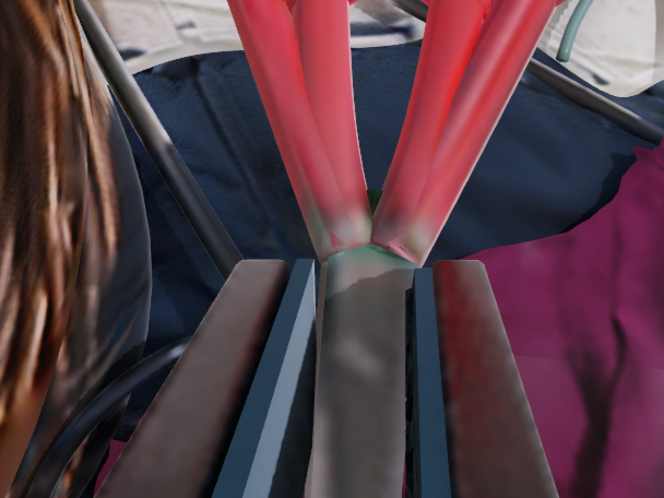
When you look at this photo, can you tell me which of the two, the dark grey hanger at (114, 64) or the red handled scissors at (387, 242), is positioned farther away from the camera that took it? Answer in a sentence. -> Of the pair the dark grey hanger at (114, 64) and the red handled scissors at (387, 242), the one farther out is the dark grey hanger.
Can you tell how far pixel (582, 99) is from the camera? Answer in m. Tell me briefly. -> The camera is separated from pixel (582, 99) by 0.301 meters.
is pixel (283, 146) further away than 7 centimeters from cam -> Yep
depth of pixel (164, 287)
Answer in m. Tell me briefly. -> Measured from the camera, pixel (164, 287) is 0.275 meters away.
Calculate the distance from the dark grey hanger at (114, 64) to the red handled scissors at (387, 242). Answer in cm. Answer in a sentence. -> The segment joining the dark grey hanger at (114, 64) and the red handled scissors at (387, 242) has a length of 19.8 centimeters.
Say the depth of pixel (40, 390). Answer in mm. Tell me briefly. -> Pixel (40, 390) lies at roughly 263 millimeters from the camera.
